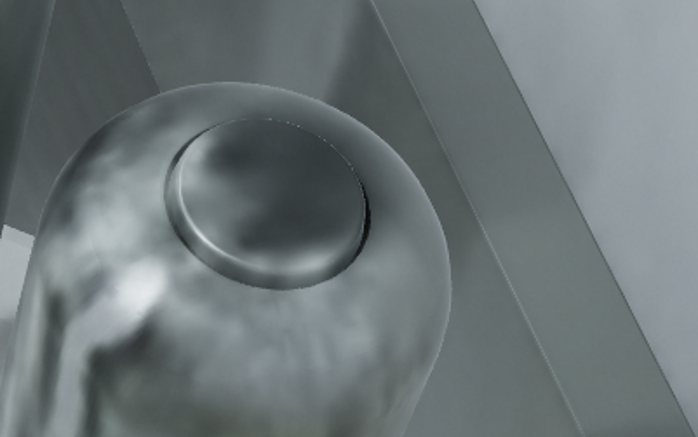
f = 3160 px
Query: So which is further, point [2, 303] or point [298, 340]?
a. point [298, 340]
b. point [2, 303]
Result: b
Query: hey which is further back, point [68, 192] or point [596, 119]
a. point [596, 119]
b. point [68, 192]
Result: a
Query: What's the camera depth reading for point [643, 46]?
a. 10.3 inches
b. 5.4 inches
c. 37.5 inches
d. 19.7 inches
Result: d
